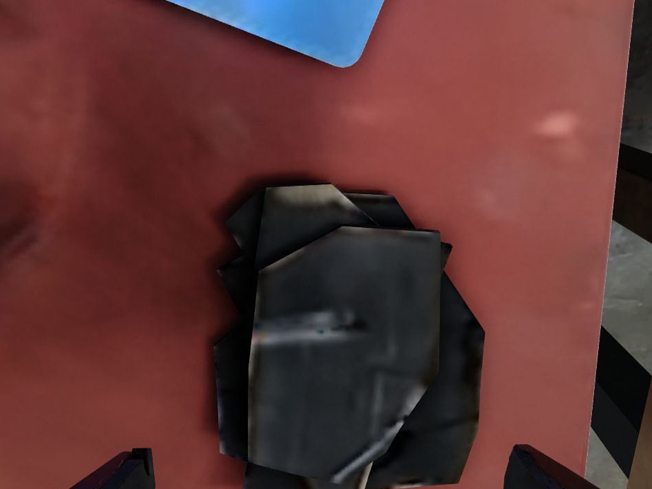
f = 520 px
(1) closer one? the point at (651, 34) / the point at (447, 470)
Format: JSON
Solution: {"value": "point at (447, 470)"}
(2) Pick the farther one: the small dark scrap at (331, 409) or the point at (248, 27). Format: JSON
Solution: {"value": "small dark scrap at (331, 409)"}
(3) Could you estimate how much farther the point at (647, 16) is from the camera than the point at (315, 381) in centimetres? A rough figure will do. Format: JSON
Solution: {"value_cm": 61}
(4) Which one is more distant from the lens: the point at (639, 95) or the point at (449, 366)? Format: JSON
Solution: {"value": "point at (639, 95)"}
